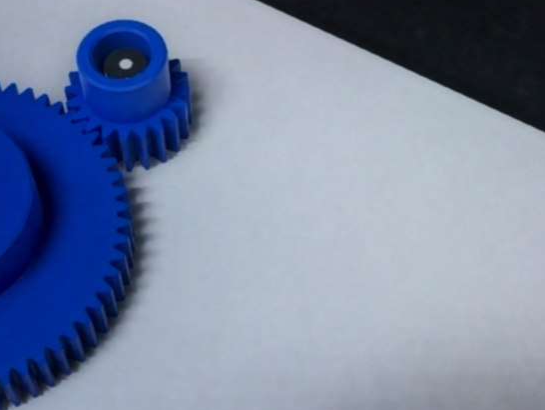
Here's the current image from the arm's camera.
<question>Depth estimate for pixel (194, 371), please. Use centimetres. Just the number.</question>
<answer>18.5</answer>
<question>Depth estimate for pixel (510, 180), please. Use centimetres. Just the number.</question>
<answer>20.5</answer>
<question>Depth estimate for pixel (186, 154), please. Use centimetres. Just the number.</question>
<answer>20.7</answer>
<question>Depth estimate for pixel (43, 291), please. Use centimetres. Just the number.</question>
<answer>18.1</answer>
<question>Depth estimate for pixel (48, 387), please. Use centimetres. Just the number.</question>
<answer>18.3</answer>
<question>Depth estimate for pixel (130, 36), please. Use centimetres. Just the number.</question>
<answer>19.6</answer>
